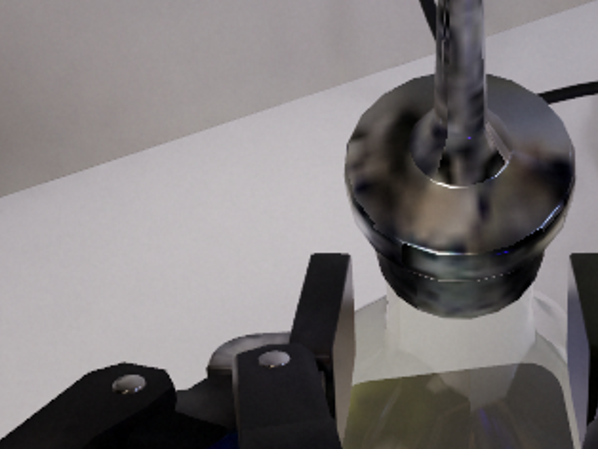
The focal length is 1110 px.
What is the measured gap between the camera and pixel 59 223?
474 mm

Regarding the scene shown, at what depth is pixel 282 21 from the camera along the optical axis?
0.452 metres

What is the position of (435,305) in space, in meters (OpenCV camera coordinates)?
(0.020, 0.012, 0.160)

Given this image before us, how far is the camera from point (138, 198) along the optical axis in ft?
1.562

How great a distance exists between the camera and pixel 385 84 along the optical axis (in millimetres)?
494

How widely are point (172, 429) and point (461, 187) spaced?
0.049 m

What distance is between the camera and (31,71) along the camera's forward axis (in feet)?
1.413

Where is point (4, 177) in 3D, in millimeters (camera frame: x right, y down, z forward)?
(-119, -19, 474)

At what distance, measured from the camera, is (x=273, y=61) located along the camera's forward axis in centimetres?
47.0

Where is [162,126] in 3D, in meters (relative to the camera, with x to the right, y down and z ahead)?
(-0.056, -0.042, 0.480)

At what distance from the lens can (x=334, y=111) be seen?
1.606 ft

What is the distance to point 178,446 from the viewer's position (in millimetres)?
149

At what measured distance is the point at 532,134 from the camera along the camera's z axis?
0.485 feet

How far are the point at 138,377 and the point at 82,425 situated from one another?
0.011 metres
